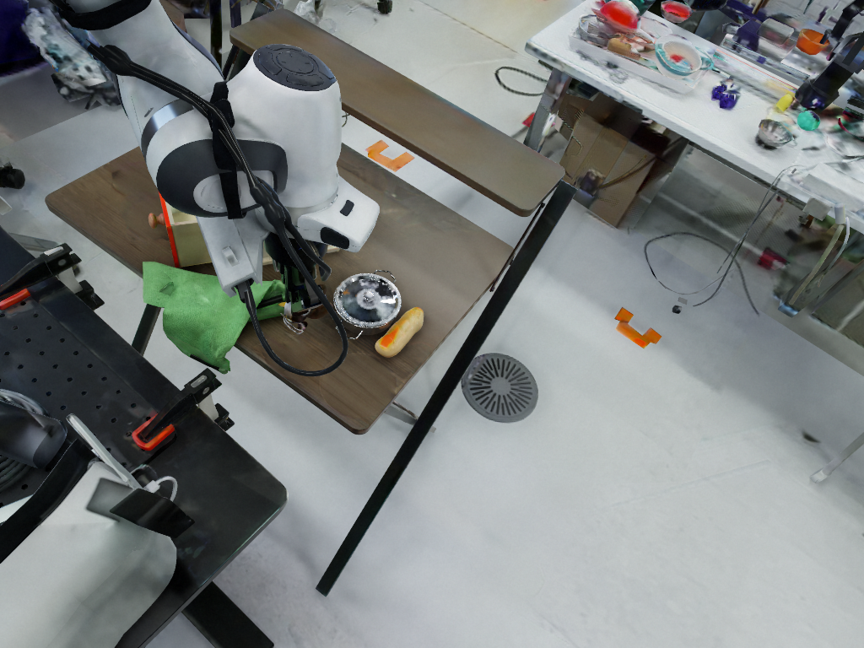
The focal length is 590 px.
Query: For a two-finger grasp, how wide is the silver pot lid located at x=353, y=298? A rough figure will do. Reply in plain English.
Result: 4 inches, roughly.
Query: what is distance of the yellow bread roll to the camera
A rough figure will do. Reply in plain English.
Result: It's roughly 34 inches from the lens.
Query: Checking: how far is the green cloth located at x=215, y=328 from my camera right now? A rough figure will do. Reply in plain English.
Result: I'd estimate 33 inches.
